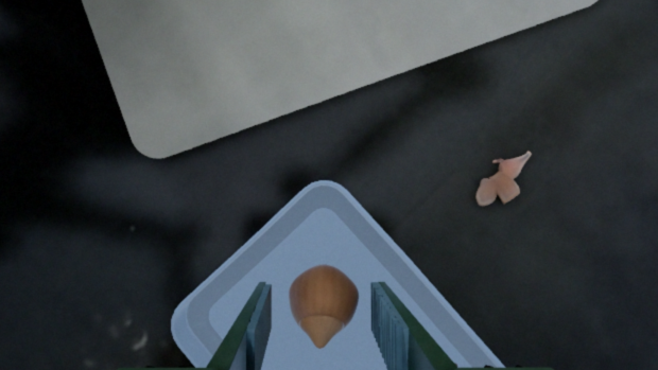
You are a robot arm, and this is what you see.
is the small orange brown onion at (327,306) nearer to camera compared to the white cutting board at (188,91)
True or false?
True.
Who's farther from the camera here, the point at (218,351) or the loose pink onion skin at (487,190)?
The loose pink onion skin at (487,190).
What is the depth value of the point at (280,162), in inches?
About 7 inches.
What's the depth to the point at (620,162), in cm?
About 20 centimeters.
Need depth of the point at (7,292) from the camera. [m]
About 0.17 meters.
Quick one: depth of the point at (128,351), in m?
About 0.18 meters.
